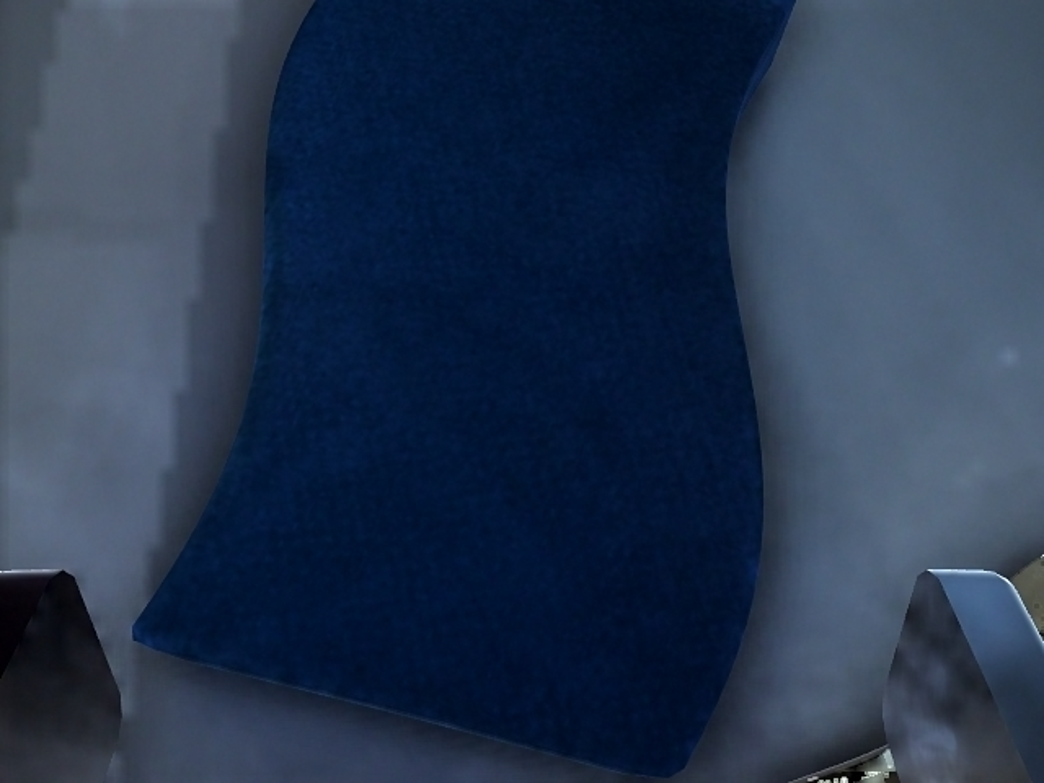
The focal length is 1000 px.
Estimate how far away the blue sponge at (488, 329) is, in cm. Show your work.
Actual size ≈ 6.3 cm
Opposite edges: (262, 271), (754, 399)
Size in the image = √((754 - 262)² + (399 - 271)²) = 508 px
Distance from the camera = focal length × actual size / size in the image = 1000 × 6.3 / 508 = 12.4 cm
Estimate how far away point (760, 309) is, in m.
0.14
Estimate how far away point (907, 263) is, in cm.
14.7
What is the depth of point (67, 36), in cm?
15.9
